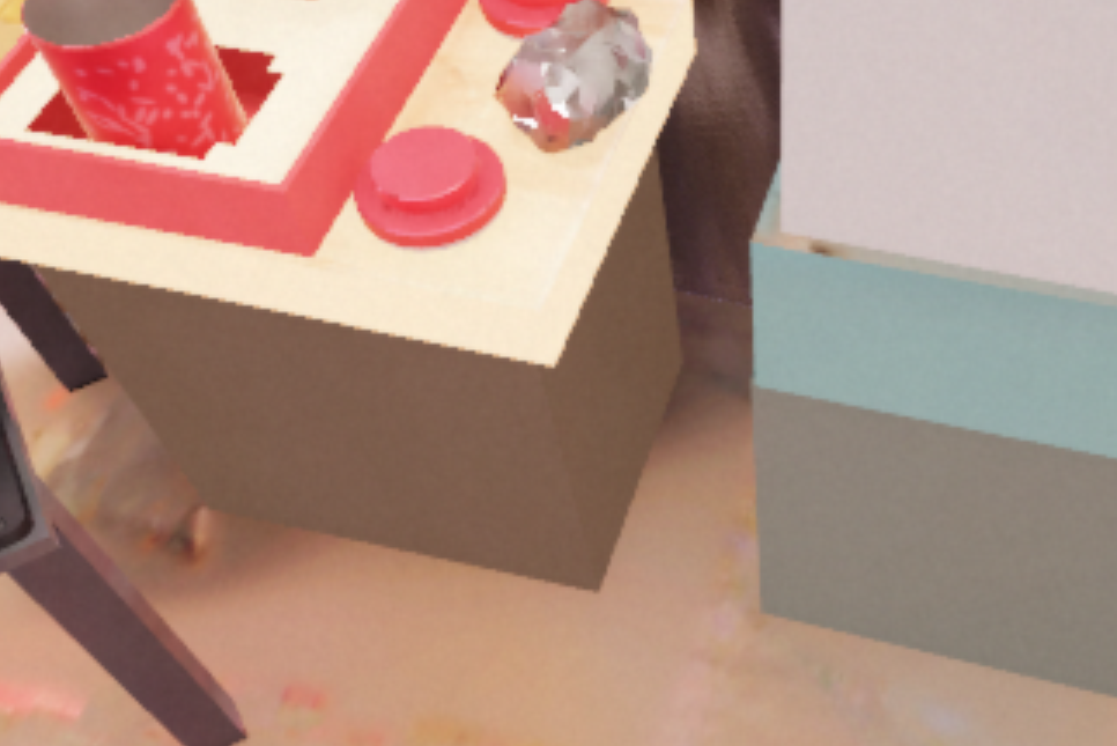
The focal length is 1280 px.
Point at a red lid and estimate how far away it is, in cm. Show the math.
Location: (424, 164)
Edges: (353, 189), (505, 189)
Size in pixels = 505 − 353 = 152 px
Actual size ≈ 9.6 cm
Depth = focal length × actual size / size in pixels = 1280 × 9.6 / 152 = 80.8 cm
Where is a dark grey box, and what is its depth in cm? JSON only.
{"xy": [1049, 584], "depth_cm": 96.0}
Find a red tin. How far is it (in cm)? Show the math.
Location: (133, 64)
Edges: (62, 93), (207, 27)
Size in pixels = √((207 − 62)² + (93 − 27)²) = 159 px
Actual size ≈ 9.4 cm
Depth = focal length × actual size / size in pixels = 1280 × 9.4 / 159 = 75.7 cm
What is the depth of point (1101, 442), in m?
0.798
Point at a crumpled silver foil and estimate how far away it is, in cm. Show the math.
Location: (563, 81)
Edges: (515, 124), (637, 21)
Size in pixels = √((637 − 515)² + (124 − 21)²) = 160 px
Actual size ≈ 10.3 cm
Depth = focal length × actual size / size in pixels = 1280 × 10.3 / 160 = 82.4 cm
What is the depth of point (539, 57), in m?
0.798
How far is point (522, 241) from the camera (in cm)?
80.0
